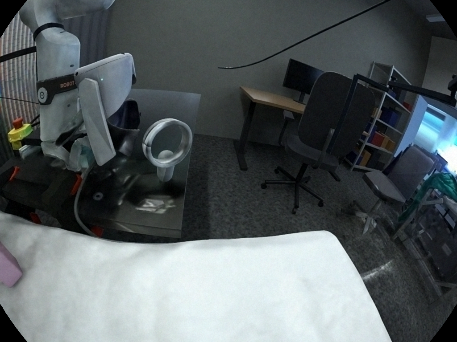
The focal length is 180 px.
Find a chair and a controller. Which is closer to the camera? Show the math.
Chair: pixel (382, 191), depth ≈ 105.5 cm
Controller: pixel (162, 162), depth ≈ 26.0 cm
Compare the depths: 26.0 < 105.5
Answer: controller
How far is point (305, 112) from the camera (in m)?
1.065
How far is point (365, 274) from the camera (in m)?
0.948
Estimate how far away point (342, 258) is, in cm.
18.0
